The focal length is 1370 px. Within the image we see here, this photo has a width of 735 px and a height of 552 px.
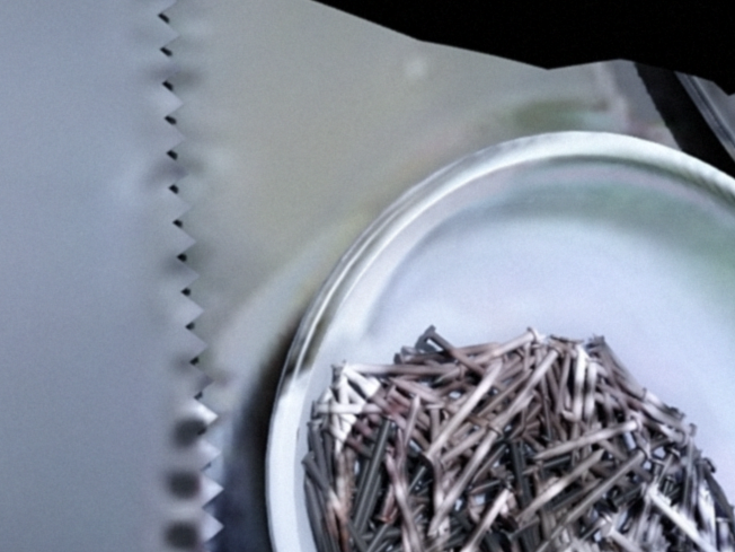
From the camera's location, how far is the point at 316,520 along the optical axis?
19.7 centimetres

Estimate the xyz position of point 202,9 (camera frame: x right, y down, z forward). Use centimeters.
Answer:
(-2.6, -4.1, 20.9)

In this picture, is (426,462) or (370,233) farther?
(426,462)

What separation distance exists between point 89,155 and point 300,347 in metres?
0.04

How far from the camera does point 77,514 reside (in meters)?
0.19

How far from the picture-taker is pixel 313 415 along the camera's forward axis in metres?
0.20

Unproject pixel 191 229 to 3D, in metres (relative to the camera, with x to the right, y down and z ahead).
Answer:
(-0.027, -0.007, 0.205)

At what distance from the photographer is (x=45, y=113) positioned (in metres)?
0.19

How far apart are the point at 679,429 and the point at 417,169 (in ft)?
0.19

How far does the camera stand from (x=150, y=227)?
19.6 cm

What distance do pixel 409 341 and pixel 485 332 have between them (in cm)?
1.3

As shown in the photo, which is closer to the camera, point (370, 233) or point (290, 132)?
point (370, 233)

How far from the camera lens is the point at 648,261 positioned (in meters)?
0.22

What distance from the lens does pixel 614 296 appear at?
223 millimetres

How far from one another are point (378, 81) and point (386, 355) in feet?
0.14

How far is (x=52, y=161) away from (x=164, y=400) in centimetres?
3.7

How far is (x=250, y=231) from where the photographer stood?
209 mm

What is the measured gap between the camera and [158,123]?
0.20 metres

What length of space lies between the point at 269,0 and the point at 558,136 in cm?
5.3

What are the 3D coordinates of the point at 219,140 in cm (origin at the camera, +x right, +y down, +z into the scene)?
(-2.3, -2.1, 20.8)
